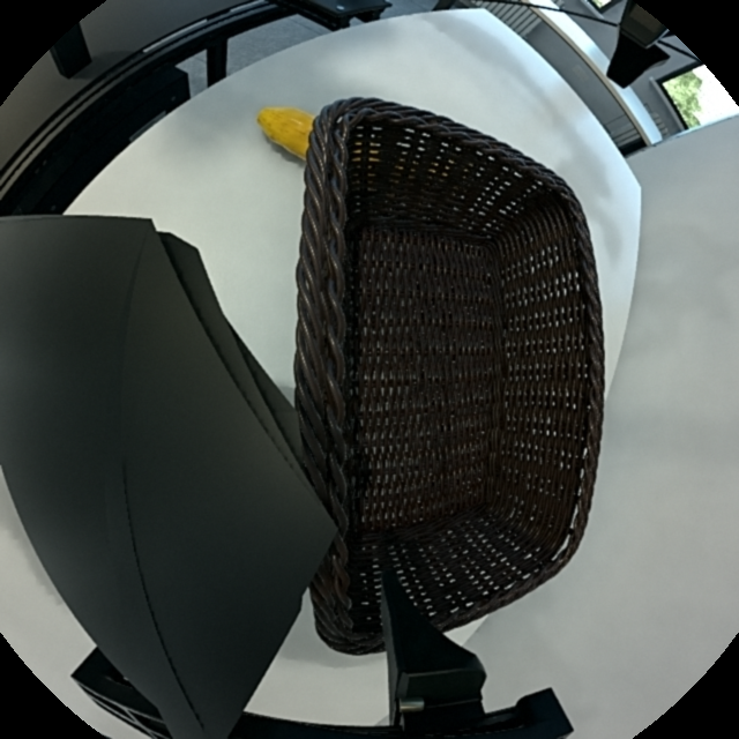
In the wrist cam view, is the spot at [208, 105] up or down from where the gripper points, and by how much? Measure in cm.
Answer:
Up 30.9 centimeters
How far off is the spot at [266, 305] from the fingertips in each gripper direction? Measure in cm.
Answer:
Left 4.6 centimeters, up 13.7 centimeters, forward 7.6 centimeters
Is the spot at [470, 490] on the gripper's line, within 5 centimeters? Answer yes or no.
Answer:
No
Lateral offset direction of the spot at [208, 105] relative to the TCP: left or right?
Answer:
Left
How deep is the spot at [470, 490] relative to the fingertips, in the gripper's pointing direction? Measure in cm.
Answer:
11.7 centimeters
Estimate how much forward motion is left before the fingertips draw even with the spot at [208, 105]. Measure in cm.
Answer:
6.0 centimeters
